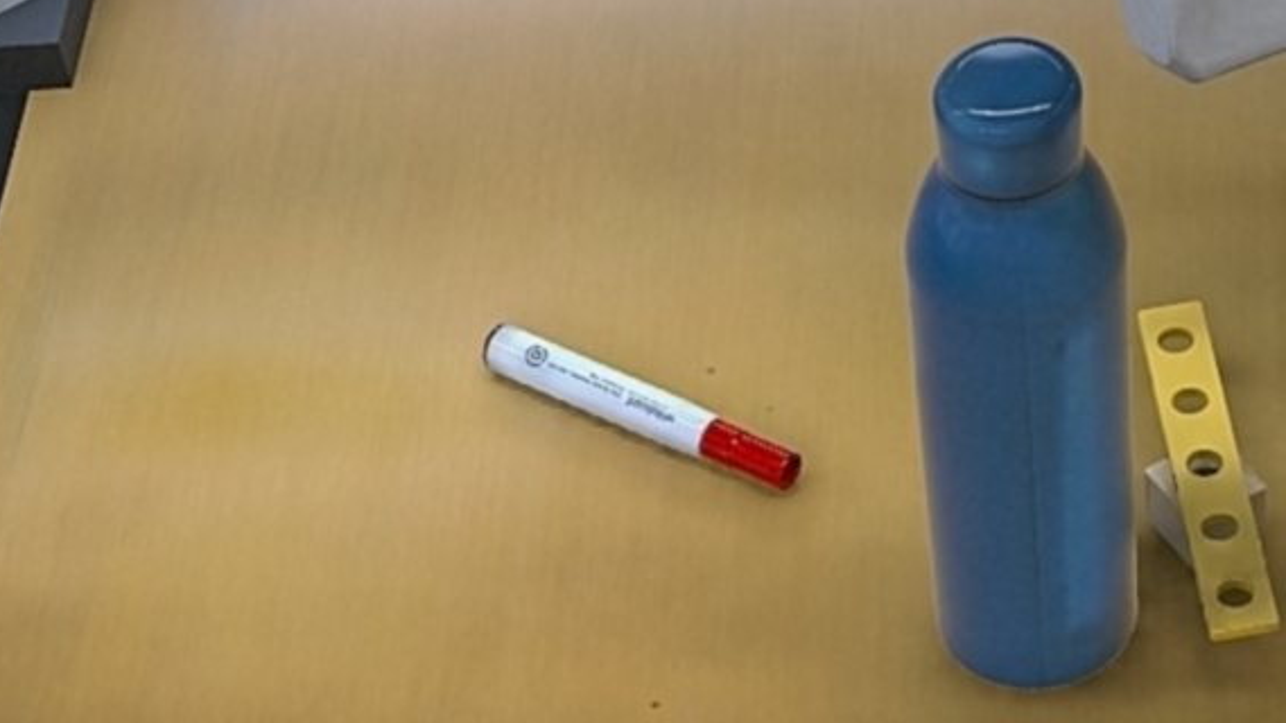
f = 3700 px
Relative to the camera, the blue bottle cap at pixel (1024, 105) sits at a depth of 42.3 inches.
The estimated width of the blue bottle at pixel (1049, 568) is 2.6 inches.
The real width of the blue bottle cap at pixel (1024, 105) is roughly 1.7 inches.
